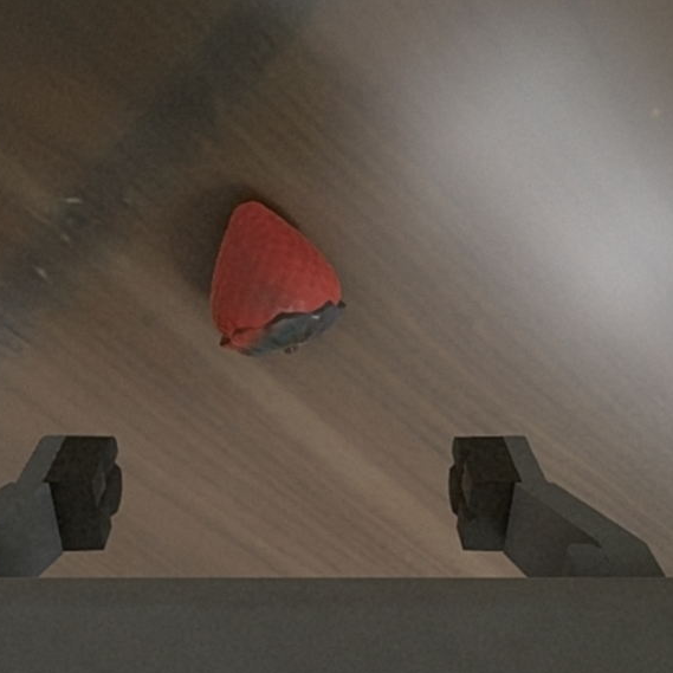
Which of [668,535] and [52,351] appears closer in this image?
[52,351]

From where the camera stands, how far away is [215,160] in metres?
0.228

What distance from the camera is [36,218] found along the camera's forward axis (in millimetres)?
235

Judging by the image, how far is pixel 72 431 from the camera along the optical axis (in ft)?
0.908

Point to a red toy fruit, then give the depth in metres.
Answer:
(259,263), 0.211 metres

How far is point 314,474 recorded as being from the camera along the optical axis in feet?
0.959

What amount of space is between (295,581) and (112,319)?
0.176m

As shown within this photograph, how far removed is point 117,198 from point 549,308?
159 millimetres

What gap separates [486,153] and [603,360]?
0.096 meters

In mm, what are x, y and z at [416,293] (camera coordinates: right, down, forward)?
(29, -16, 255)

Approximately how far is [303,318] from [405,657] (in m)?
0.131

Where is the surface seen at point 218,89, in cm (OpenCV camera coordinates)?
(-3.8, -7.9, 21.8)

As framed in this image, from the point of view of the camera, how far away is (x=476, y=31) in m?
0.214

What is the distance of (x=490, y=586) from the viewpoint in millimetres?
102

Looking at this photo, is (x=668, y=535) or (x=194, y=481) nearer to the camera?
(x=194, y=481)

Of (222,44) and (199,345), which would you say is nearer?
(222,44)

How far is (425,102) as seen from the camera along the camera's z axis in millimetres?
223

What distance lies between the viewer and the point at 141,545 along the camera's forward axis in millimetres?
307
